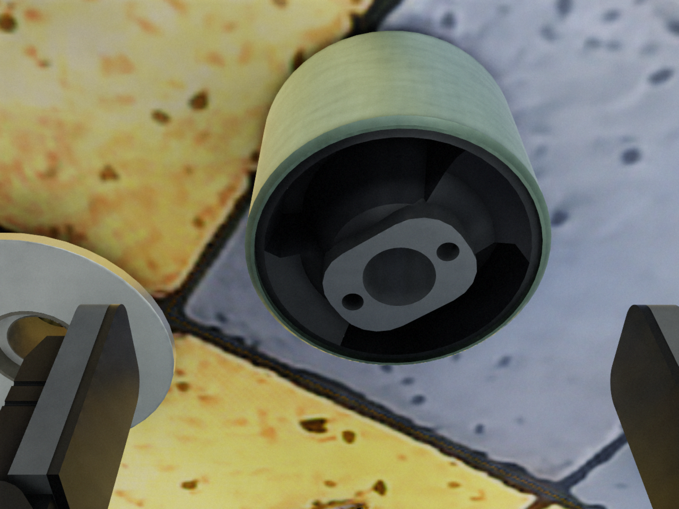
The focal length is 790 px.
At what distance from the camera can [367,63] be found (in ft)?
0.54

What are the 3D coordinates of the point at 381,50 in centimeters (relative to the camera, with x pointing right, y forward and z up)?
(0.9, 16.9, 4.4)

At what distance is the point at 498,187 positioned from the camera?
0.502 ft

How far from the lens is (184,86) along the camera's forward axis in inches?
7.69

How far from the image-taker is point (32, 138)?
0.669ft

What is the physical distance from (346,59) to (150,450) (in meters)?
0.17

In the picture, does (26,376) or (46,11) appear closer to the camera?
(26,376)

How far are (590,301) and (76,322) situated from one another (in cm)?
15.9

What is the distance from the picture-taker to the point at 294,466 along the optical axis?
0.28 m

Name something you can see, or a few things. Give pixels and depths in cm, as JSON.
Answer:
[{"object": "greenish-grey cylinder", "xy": [382, 146], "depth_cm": 16.0}]

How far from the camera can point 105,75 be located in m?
0.19

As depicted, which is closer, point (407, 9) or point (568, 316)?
point (407, 9)

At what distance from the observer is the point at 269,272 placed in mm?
164

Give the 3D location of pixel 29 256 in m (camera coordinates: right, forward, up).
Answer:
(-0.078, 0.199, -0.001)

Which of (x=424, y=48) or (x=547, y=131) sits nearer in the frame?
(x=424, y=48)

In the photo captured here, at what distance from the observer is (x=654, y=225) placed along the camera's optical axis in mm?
218

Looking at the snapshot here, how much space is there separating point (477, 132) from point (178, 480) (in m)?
0.19

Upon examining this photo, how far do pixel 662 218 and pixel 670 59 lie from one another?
0.152ft
